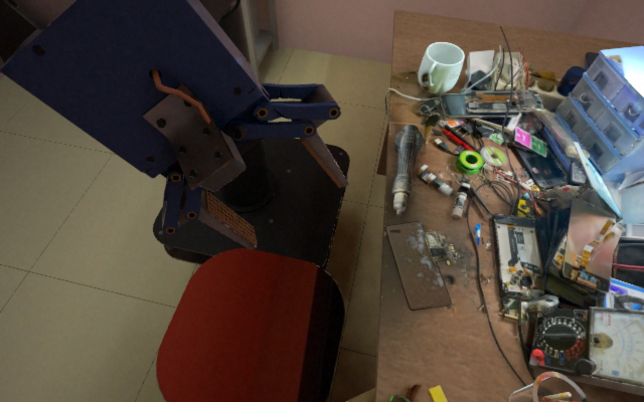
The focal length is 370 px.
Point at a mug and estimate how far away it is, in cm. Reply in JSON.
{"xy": [442, 60], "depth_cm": 90.6}
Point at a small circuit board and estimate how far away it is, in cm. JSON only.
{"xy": [445, 251], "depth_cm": 66.1}
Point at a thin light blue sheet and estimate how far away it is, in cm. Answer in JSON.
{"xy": [599, 182], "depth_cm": 63.9}
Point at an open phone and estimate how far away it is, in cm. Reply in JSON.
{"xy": [499, 99], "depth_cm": 82.9}
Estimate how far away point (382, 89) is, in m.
2.008
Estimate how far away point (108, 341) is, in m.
1.275
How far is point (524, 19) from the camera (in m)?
1.777
